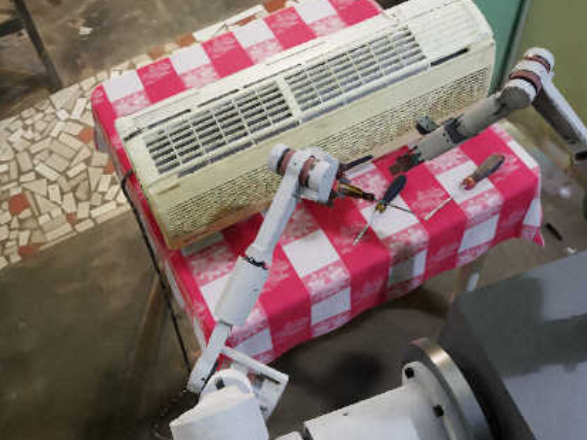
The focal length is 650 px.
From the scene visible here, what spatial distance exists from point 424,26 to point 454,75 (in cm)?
12.0

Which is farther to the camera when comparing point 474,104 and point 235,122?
point 474,104

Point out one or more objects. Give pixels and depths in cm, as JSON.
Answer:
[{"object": "yellow handled screwdriver", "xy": [348, 190], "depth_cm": 128.4}, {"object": "brownish-grey handled screwdriver", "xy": [468, 182], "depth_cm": 145.8}]

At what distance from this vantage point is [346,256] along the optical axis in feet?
4.56

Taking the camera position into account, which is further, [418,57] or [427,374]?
[418,57]

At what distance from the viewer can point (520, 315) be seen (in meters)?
0.58

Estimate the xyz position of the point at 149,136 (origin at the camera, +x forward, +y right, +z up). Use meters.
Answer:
(1.237, -0.276, 0.159)

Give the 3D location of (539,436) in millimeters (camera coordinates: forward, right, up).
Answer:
(521, 196, -173)

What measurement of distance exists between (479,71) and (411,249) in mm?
404

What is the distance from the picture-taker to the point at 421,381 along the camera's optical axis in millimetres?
604

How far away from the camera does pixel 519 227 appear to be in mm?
1599

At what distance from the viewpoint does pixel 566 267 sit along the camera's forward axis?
0.61 metres

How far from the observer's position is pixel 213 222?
133.6cm

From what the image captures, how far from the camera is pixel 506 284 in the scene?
1.969 ft

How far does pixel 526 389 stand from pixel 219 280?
35.35 inches

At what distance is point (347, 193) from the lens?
1286 millimetres

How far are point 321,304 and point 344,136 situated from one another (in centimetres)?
35.9

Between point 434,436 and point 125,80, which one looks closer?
point 434,436
